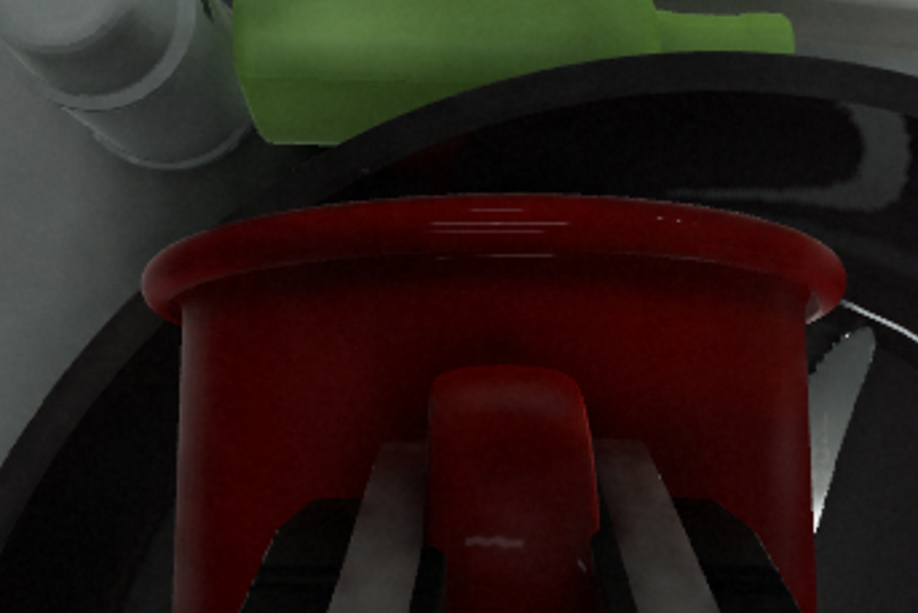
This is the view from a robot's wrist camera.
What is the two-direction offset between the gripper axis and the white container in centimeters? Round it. Left: 7 centimetres; up: 4 centimetres.
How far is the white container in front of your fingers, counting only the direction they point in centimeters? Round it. Roughly 10 centimetres.
